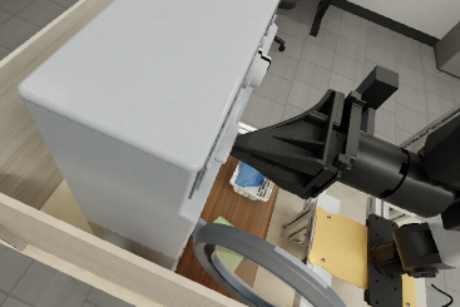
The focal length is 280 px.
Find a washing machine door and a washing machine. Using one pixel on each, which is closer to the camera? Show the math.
Washing machine door: pixel (292, 282), depth ≈ 30.9 cm
Washing machine: pixel (134, 157), depth ≈ 20.9 cm
Depths: 20.9 < 30.9
Closer to the camera: washing machine
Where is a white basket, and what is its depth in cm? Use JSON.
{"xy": [268, 189], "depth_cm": 68.6}
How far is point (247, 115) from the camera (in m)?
2.042
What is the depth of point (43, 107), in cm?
19.7
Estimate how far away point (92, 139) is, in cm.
21.2
